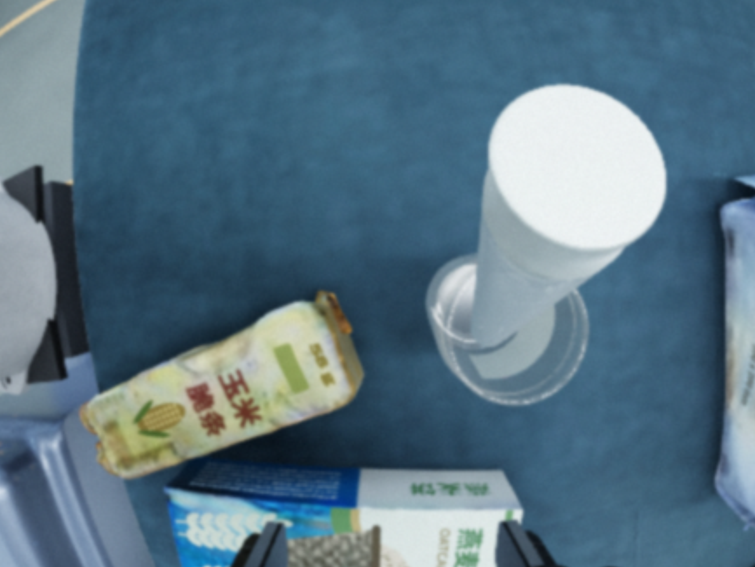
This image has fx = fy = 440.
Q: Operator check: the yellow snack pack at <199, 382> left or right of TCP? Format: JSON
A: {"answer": "left"}
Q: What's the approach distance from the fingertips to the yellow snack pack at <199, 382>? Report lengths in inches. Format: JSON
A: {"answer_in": 2.3}
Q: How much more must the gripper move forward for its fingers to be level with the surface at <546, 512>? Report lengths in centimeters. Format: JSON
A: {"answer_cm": 10.3}
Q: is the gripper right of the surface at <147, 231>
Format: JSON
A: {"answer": true}
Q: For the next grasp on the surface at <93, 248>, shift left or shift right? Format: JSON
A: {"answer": "left"}
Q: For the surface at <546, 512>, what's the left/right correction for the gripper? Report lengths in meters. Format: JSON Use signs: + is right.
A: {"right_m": 0.111}
